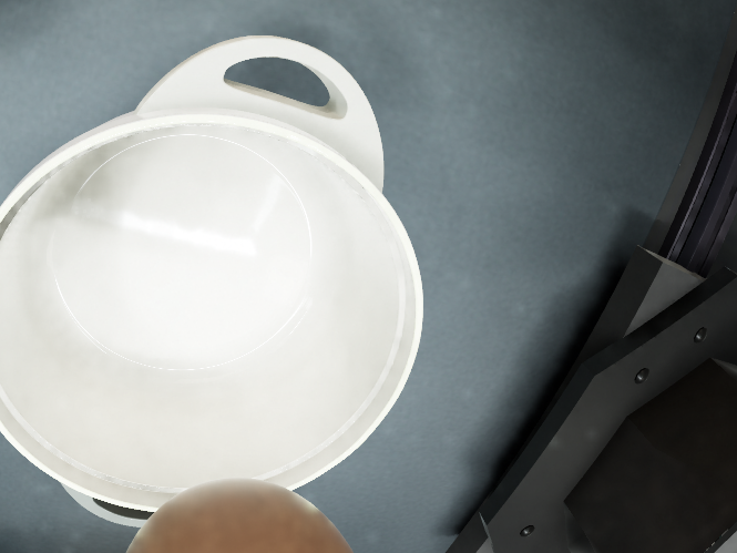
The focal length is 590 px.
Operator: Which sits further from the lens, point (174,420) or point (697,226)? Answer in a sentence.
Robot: The more distant is point (697,226).
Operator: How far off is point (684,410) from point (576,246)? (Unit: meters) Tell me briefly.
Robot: Around 0.088 meters.
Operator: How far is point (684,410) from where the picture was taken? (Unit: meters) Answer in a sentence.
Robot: The depth is 0.231 meters.
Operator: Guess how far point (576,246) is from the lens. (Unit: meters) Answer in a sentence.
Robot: It's roughly 0.239 meters from the lens.
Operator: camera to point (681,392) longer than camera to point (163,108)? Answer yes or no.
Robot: Yes.
